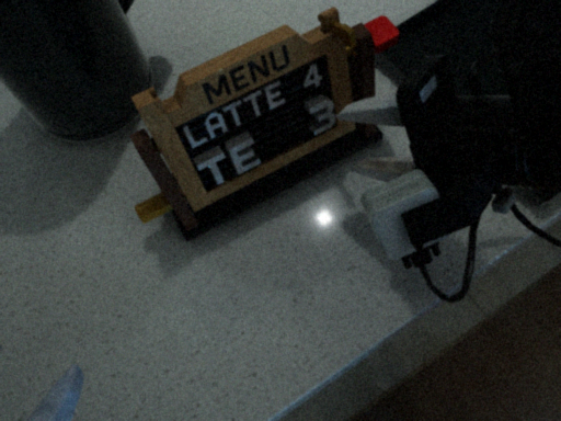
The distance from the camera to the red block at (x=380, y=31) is 404 millimetres.
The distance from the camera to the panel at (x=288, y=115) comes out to 417 millimetres.
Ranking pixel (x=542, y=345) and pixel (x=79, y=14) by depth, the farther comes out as pixel (x=542, y=345).
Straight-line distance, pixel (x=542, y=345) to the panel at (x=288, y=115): 1040 millimetres.
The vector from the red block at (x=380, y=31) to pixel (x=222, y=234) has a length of 225 millimetres.
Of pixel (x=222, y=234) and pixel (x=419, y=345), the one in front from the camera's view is pixel (x=222, y=234).
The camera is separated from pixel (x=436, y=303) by 419 millimetres.
